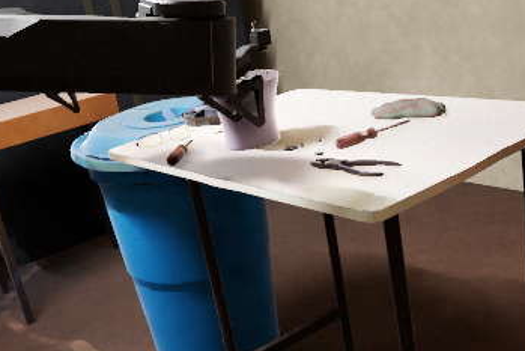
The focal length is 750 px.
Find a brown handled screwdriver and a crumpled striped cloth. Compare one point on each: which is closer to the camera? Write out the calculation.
Brown handled screwdriver: at (355, 139), depth ~ 144.7 cm
Crumpled striped cloth: at (388, 113), depth ~ 159.8 cm
Depths: 144.7 < 159.8
Answer: brown handled screwdriver
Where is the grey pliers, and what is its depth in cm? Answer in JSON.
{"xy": [334, 164], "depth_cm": 131.9}
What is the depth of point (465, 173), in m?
1.21
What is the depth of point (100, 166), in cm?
196.9
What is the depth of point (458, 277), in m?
2.72
